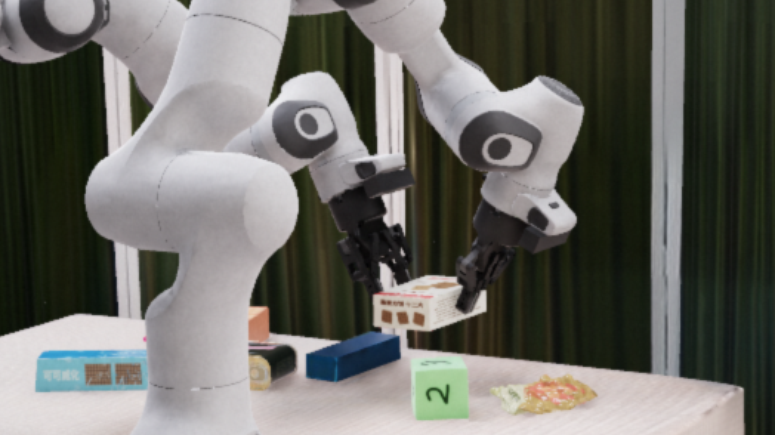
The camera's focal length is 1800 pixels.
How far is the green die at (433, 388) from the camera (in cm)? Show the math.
Actual span ≈ 7.4 cm
Edges: (411, 388), (468, 388)
Apparent span = 468 - 411 = 57 px
Depth = focal length · actual span / apparent span = 1800 · 7.4 / 57 = 233.7 cm
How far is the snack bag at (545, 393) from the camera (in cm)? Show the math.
Actual span ≈ 11.7 cm
Edges: (501, 400), (588, 387)
Apparent span = √((588 - 501)² + (400 - 387)²) = 88 px
Depth = focal length · actual span / apparent span = 1800 · 11.7 / 88 = 239.3 cm
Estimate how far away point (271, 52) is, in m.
1.940
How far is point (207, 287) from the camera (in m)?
1.880
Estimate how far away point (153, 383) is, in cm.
193.3
